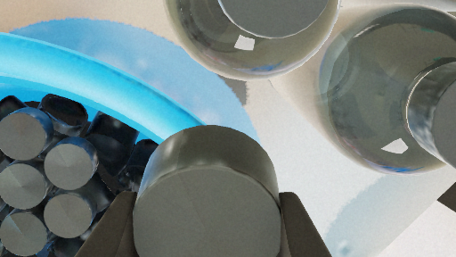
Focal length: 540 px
Operator: the grey cap near column 77, row 155 how wide
Robot: ~1.2 inches
Operator: distance from camera to the dark bottle cap near column 36, row 133?
Robot: ~12.0 inches
